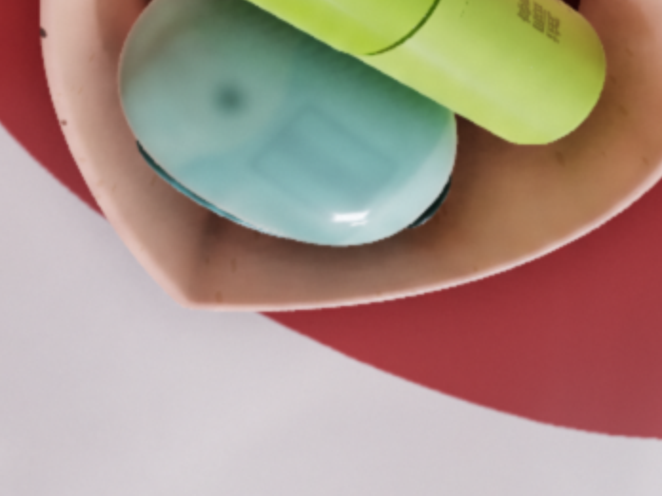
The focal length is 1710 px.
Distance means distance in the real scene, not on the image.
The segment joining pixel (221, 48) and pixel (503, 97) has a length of 3.0 centimeters.
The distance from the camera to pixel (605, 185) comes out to 19.8 centimeters.
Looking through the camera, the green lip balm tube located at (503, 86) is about 18.0 centimeters away.
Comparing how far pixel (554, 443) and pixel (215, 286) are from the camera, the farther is pixel (554, 443).
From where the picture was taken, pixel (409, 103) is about 18.7 centimeters away.
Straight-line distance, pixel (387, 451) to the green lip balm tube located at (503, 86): 8.4 centimeters.
